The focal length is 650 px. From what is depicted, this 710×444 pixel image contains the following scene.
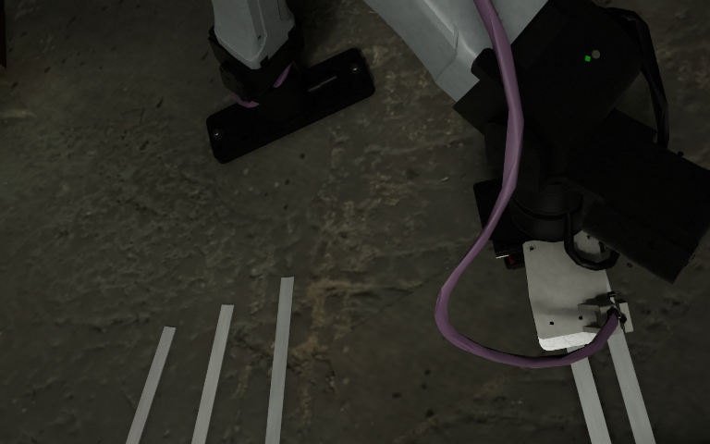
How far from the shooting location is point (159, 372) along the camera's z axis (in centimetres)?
65.5

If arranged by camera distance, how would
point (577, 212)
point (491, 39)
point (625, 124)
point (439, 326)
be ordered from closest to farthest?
point (491, 39) < point (439, 326) < point (625, 124) < point (577, 212)

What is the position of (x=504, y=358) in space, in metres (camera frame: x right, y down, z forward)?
(0.082, 0.075, 0.360)

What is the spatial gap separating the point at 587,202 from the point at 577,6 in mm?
113

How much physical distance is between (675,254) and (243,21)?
37.1 centimetres

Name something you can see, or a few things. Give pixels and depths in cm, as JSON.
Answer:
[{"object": "straight strip", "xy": [627, 366], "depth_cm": 52.6}, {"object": "flat white strip", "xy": [589, 413], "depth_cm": 50.7}]

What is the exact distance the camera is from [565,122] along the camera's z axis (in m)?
0.31

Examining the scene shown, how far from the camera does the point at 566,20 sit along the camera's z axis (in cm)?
31.7

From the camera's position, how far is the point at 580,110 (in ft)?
1.04

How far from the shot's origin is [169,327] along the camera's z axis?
674mm

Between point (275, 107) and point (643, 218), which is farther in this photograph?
point (275, 107)

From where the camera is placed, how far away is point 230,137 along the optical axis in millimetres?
752

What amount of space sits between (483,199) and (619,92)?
0.18m

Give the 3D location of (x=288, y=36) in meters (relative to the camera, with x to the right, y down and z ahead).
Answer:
(-0.062, -0.174, 0.613)

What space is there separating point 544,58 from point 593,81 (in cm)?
2.7

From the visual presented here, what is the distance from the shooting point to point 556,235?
45.6 centimetres

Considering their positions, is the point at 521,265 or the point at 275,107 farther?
the point at 275,107

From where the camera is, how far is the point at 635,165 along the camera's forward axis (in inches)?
13.77
